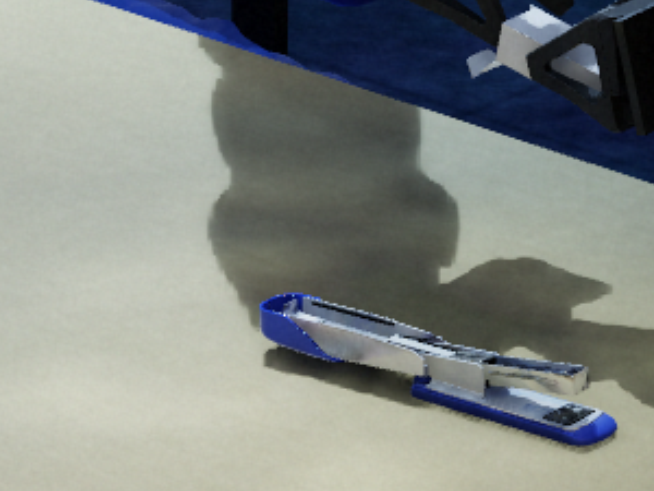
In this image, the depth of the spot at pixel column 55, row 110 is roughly 4.0 m.
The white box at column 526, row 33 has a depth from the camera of 3.6 m.
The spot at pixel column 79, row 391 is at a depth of 3.6 m.
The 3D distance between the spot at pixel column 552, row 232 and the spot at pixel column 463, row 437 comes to 0.3 m.
